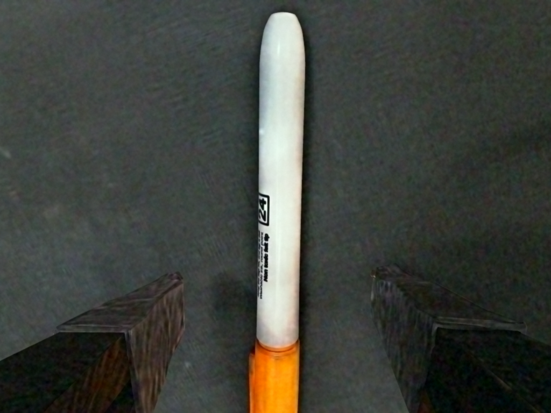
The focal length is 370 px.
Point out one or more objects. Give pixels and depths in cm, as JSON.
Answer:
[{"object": "orange cylinder", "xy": [266, 371], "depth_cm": 10.6}, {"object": "white pen", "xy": [272, 329], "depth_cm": 10.2}]

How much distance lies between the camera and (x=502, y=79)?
0.317 feet

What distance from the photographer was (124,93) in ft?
0.323

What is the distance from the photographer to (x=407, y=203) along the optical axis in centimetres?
10.5

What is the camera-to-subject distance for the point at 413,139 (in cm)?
10.1

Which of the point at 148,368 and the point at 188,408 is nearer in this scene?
the point at 148,368

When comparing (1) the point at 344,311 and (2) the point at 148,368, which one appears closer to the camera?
(2) the point at 148,368

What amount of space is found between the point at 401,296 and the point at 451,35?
68 mm

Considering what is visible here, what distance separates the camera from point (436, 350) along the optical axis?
6.2 cm

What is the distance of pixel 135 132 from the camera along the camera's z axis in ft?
0.331

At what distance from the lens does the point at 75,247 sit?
0.110 meters

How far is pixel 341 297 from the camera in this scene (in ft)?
0.371

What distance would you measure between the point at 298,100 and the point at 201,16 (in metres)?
0.034

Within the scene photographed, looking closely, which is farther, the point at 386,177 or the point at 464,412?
the point at 386,177

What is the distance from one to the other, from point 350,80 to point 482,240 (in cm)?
6.0

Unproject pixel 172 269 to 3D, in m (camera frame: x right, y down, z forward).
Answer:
(-0.031, 0.019, 0.111)

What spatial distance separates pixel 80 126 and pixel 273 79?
0.055 meters

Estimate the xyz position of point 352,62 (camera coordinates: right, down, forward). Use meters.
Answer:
(0.020, -0.037, 0.096)
